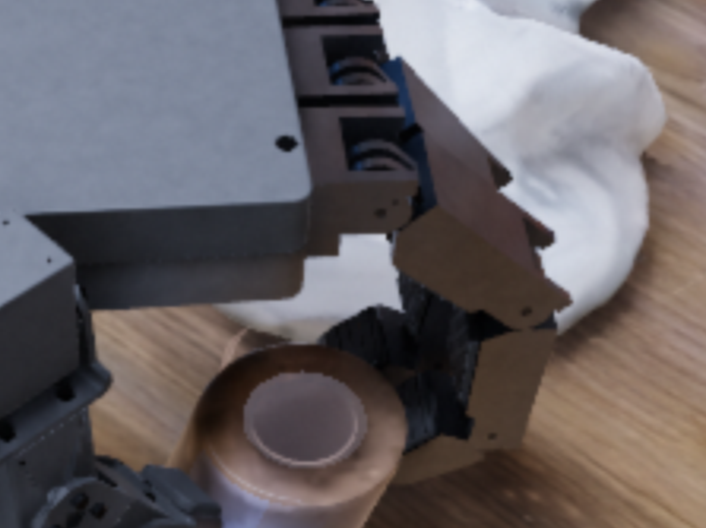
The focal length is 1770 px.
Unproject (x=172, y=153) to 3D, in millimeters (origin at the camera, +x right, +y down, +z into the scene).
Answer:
(-40, -25, 397)

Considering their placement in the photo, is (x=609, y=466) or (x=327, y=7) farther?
(x=609, y=466)

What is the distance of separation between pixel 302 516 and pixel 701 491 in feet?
0.516

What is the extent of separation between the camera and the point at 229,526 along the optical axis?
18.36 inches

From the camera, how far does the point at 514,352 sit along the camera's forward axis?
1.482ft

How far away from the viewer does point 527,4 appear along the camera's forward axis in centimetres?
61.0

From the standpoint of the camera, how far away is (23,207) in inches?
15.07

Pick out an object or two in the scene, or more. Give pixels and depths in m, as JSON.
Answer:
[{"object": "tape roll", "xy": [248, 434], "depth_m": 0.468}]

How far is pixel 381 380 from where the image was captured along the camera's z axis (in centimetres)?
48.5

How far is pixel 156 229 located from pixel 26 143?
3.4 centimetres

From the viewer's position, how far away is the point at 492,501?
0.553m

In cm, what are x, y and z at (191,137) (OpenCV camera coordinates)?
(-3.6, -2.8, 40.1)

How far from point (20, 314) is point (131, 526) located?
8.8 centimetres

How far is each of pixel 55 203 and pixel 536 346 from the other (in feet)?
0.436

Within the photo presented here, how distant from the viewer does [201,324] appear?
600mm

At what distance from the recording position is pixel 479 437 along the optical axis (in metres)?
0.478

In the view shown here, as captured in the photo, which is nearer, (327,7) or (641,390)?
(327,7)
